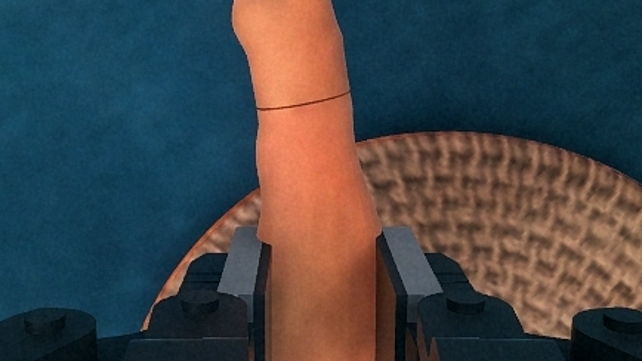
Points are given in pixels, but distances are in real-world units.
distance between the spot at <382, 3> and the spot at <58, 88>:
0.075 metres
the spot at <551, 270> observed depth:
0.200 metres
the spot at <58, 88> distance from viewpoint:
0.195 metres
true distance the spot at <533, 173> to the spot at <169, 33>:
0.087 metres
